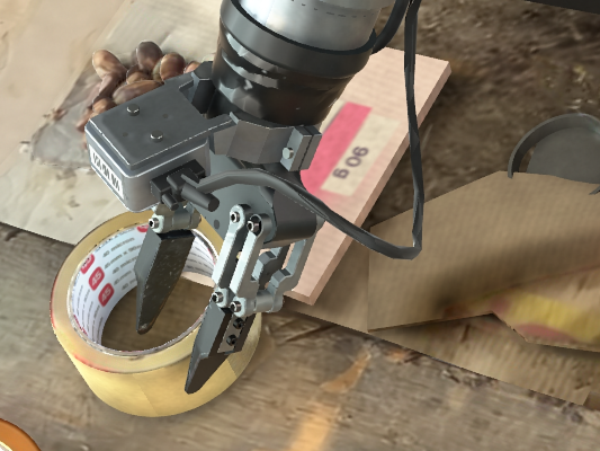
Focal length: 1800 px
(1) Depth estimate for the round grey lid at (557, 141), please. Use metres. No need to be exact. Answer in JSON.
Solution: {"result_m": 1.3}
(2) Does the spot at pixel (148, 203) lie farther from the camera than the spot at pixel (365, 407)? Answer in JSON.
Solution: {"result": false}
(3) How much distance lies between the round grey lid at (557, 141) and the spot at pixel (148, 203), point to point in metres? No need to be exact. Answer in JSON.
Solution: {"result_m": 0.6}
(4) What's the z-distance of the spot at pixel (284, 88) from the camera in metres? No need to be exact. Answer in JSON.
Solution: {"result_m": 0.8}
